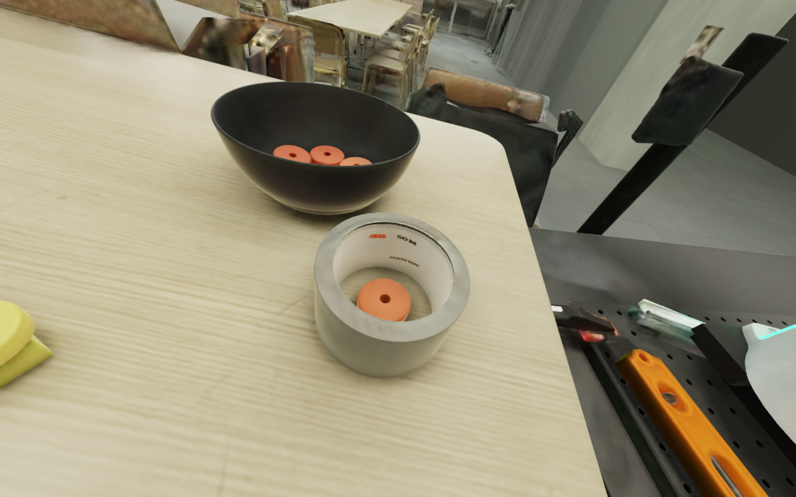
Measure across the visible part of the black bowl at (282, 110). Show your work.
Real size ≈ 14.0 cm
Edge pixels: (215, 128), (407, 166)
Size in pixels = √((407 - 215)² + (166 - 128)²) = 196 px
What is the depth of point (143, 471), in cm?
11.7
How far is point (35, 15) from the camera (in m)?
0.470
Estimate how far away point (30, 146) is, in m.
0.242
